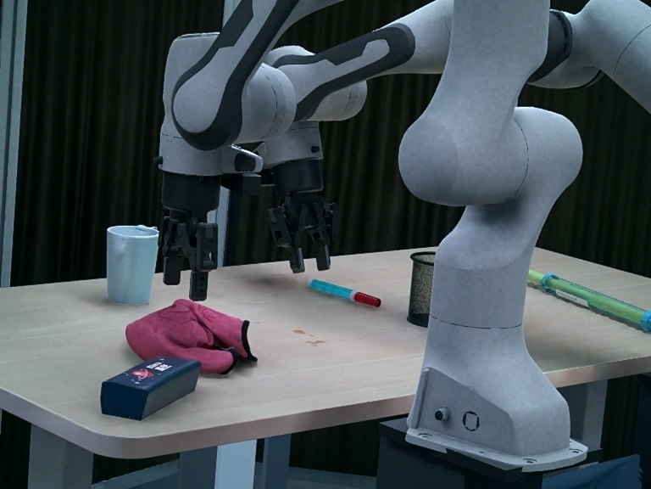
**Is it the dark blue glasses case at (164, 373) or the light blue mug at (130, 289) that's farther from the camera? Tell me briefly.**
Farther: the light blue mug

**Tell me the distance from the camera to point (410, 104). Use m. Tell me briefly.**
Estimated at 3.64 metres.

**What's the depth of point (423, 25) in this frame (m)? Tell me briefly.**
Maybe 2.89 metres.

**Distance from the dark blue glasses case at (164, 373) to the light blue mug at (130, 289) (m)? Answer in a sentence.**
It's about 0.51 metres.

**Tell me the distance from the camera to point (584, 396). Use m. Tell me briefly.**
3.28 metres or so.

